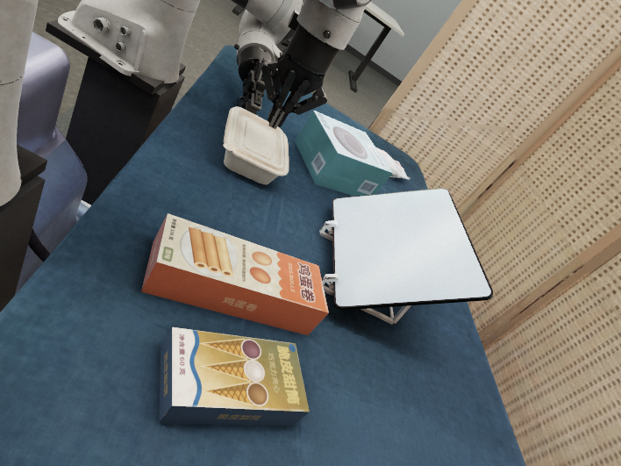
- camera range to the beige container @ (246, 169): 767 millimeters
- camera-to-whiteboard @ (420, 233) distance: 720 millimeters
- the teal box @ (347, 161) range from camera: 894 millimeters
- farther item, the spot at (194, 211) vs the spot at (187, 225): the spot at (194, 211)
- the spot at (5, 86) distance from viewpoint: 388 millimeters
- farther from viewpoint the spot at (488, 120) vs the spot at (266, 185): the spot at (488, 120)
